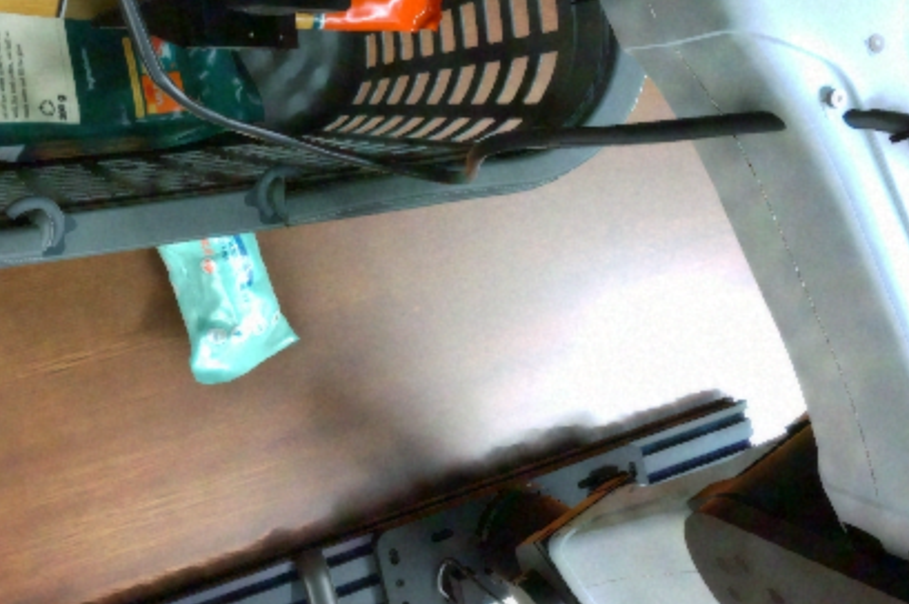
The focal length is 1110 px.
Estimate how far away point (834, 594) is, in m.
0.325
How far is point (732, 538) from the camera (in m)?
0.364
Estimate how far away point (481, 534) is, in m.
0.712
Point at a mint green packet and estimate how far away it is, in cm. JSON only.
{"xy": [234, 329], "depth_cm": 66.5}
